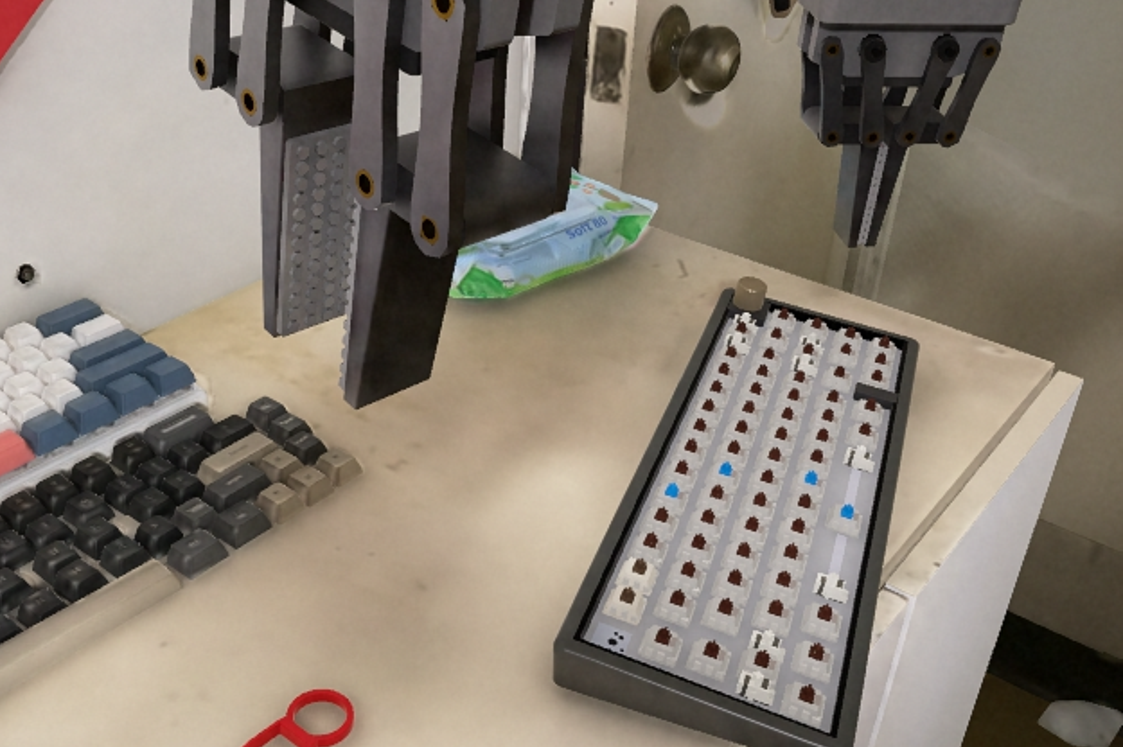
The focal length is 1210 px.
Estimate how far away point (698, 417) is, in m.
0.61
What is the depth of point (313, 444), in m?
0.61
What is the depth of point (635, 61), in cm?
93.7
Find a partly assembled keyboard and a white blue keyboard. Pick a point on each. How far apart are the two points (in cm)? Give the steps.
Partly assembled keyboard: pixel (822, 446), depth ≈ 59.9 cm
White blue keyboard: pixel (69, 395), depth ≈ 60.8 cm
Difference in the image plane ≈ 37.6 cm
Depth difference = 60.8 - 59.9 = 0.9 cm
Straight-line distance = sqrt(difference in the image plane^2 + depth difference^2) = sqrt(37.6^2 + 0.9^2) = 37.6 cm
